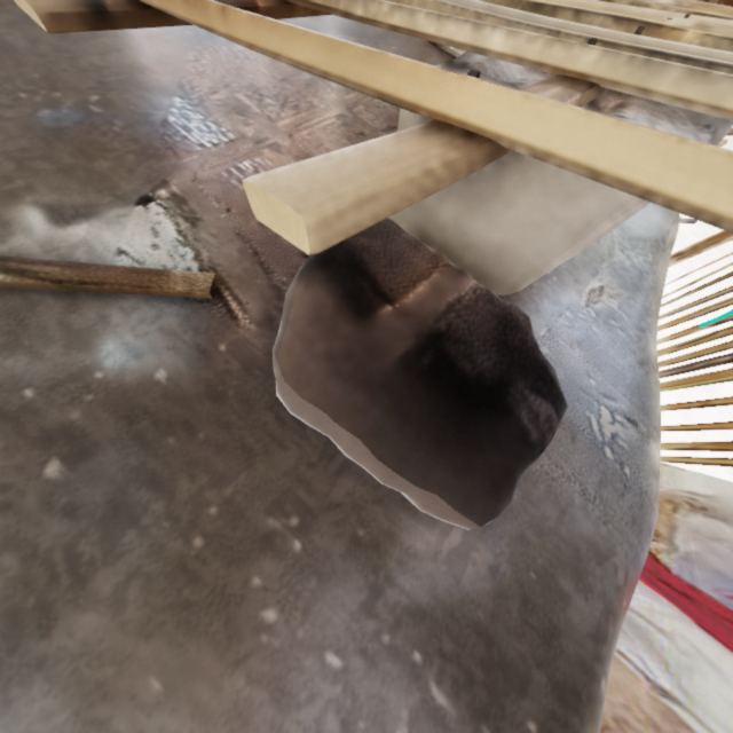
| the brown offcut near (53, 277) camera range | 0.11 m |
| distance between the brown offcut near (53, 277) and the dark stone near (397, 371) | 0.17 m |
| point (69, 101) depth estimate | 0.15 m |
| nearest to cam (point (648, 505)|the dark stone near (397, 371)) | the dark stone near (397, 371) |
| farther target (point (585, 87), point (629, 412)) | point (629, 412) |
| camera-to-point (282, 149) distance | 0.18 m |
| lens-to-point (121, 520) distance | 0.09 m |
